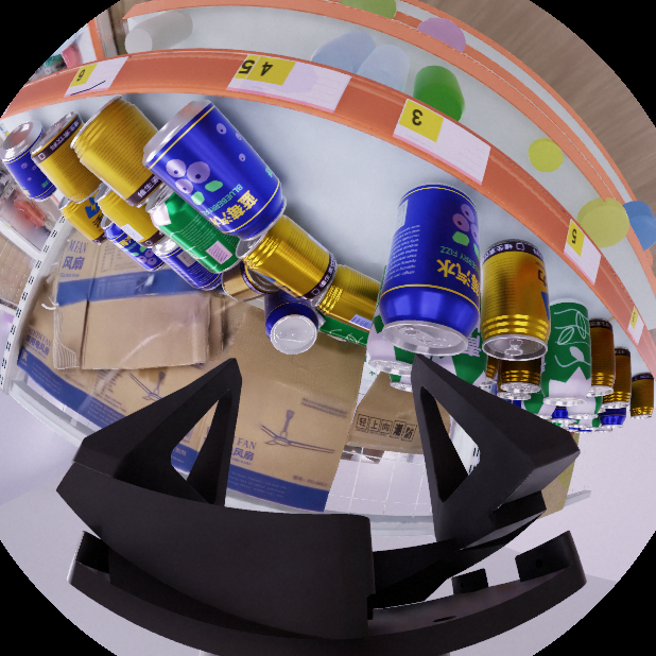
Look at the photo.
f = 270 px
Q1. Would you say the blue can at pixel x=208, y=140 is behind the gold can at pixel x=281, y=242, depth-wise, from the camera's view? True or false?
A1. false

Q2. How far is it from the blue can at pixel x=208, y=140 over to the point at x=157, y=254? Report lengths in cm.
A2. roughly 19.0 centimetres

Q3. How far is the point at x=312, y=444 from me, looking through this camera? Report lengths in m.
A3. roughly 0.348 metres

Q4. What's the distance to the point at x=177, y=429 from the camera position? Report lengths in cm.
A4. roughly 6.4 centimetres

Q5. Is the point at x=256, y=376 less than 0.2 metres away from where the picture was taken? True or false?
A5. false

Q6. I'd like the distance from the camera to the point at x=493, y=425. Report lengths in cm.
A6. roughly 5.4 centimetres

